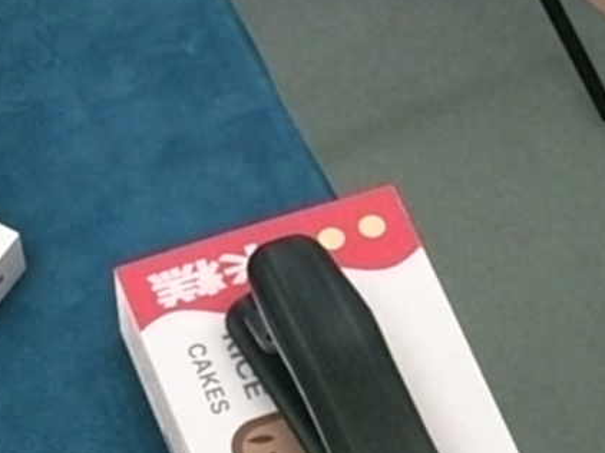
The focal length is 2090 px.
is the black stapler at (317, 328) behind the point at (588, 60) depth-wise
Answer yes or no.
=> no
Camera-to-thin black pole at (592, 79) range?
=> 192.7 centimeters
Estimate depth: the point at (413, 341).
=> 77.7 centimeters
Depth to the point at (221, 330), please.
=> 78.1 centimeters
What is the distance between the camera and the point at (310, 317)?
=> 72.6 centimeters
